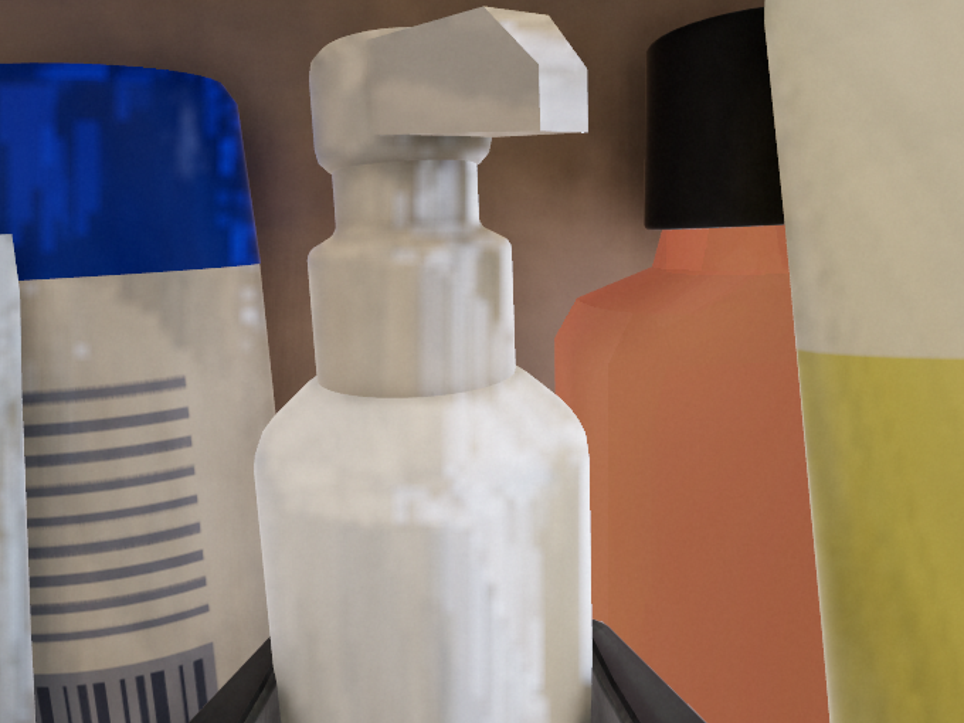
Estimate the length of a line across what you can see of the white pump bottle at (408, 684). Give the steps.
Actual size ≈ 3.6 cm
Opposite edges: (278, 687), (590, 682)
Apparent size = √((590 - 278)² + (687 - 682)²) = 312 px
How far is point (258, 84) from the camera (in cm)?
13.0
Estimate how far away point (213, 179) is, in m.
0.097
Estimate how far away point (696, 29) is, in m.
0.097
